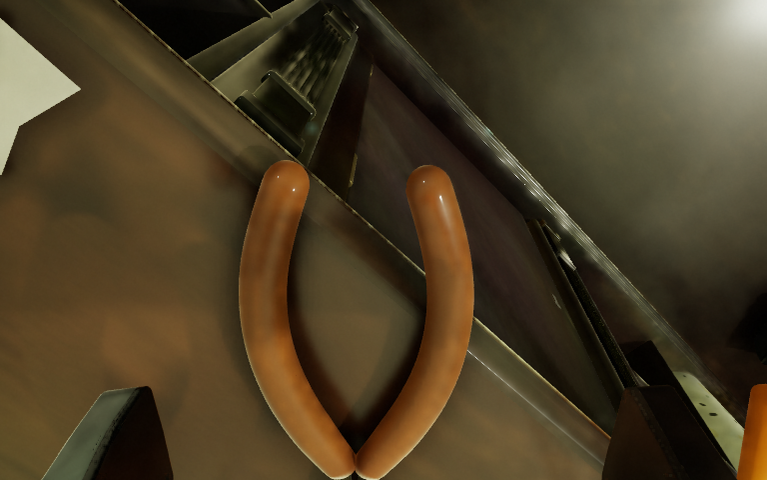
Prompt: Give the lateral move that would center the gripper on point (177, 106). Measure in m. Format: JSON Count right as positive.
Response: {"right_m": -0.040}

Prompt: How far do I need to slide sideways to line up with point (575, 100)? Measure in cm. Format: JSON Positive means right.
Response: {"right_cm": 12.5}

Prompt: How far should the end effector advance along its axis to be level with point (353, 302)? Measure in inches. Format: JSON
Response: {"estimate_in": 1.4}

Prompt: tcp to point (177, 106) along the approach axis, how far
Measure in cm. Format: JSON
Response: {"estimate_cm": 3.4}

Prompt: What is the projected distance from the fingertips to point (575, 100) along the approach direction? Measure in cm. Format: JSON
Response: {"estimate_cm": 28.8}

